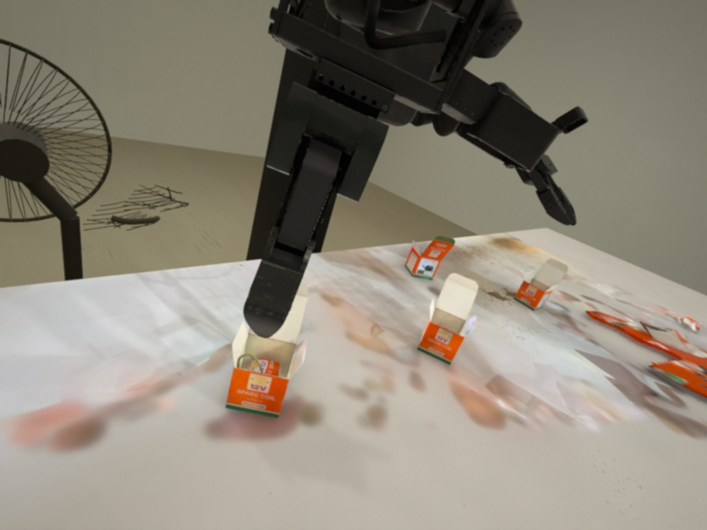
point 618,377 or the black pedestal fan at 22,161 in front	point 618,377
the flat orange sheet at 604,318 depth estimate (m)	0.787
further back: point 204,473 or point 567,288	point 567,288
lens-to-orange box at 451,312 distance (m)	0.501
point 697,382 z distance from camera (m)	0.626
